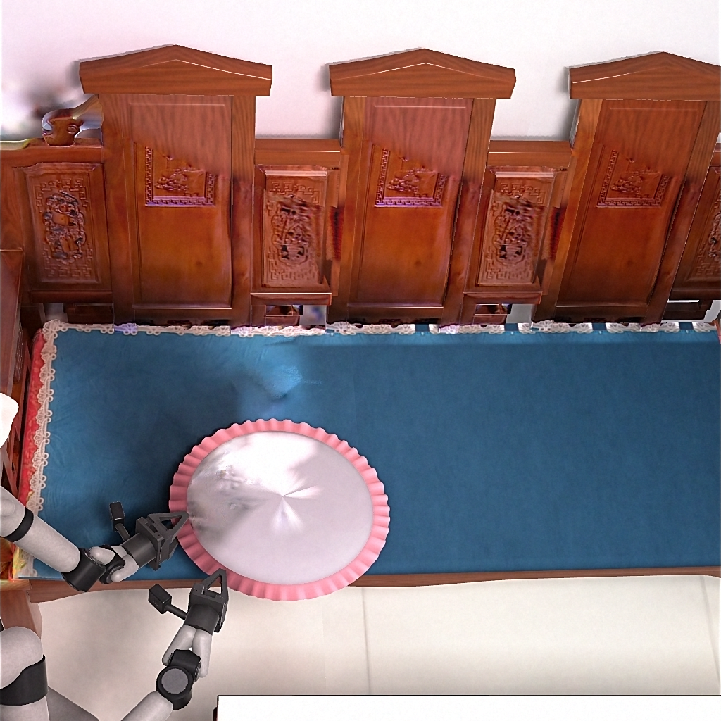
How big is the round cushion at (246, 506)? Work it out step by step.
Real span: about 43.8 cm
Opposite edges: (169, 500), (390, 519)
Span in pixels = sqrt((390 - 169)^2 + (519 - 500)^2) = 222 px
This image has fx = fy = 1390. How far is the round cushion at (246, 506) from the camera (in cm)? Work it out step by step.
Distance = focal length * real span / span in pixels = 1390 * 43.8 / 222 = 274.2 cm
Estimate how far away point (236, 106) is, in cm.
258.3
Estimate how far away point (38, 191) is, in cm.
269.0
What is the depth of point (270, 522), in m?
2.675
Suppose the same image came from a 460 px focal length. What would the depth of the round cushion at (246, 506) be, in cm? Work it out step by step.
Distance = focal length * real span / span in pixels = 460 * 43.8 / 222 = 90.8 cm
